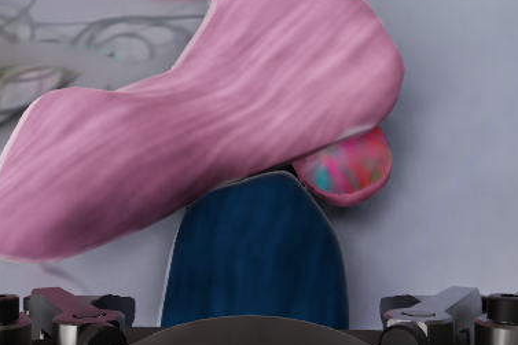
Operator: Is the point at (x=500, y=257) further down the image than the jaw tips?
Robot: no
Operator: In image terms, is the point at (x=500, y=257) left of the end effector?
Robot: no
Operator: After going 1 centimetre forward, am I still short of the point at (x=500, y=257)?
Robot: yes
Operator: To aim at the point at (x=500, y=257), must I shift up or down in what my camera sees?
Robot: up
